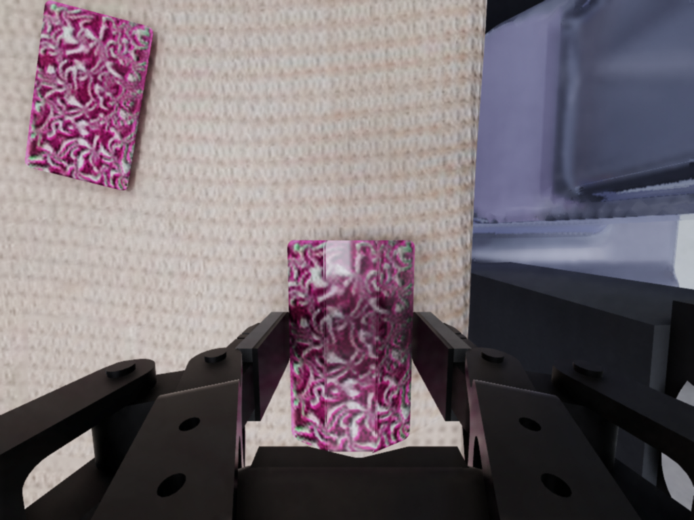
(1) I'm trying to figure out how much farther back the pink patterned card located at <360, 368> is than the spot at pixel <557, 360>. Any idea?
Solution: 3.8 centimeters
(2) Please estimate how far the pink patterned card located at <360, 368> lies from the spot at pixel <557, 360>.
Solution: 6.3 centimeters
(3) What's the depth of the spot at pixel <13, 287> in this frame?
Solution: 14.6 centimeters
